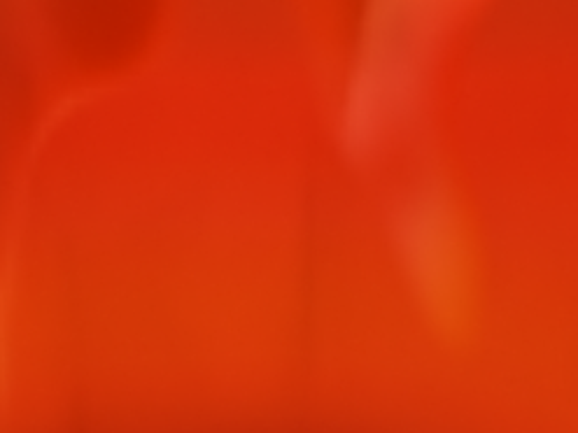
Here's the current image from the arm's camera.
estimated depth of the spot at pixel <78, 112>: 8.3 cm.
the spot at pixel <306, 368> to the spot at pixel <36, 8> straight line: 4.8 cm.
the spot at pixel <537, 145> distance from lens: 7.4 cm.
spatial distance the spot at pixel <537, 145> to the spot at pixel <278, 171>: 2.7 cm.
